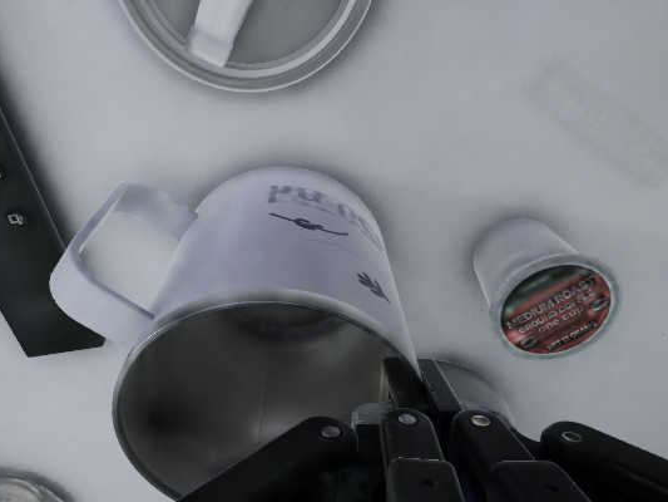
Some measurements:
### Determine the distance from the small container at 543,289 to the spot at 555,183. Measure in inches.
2.1 in

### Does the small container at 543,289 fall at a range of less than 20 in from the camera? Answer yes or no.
yes

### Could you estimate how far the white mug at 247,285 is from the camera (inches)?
5.1 in

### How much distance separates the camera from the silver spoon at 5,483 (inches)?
11.5 in

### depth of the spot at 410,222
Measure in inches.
9.0 in

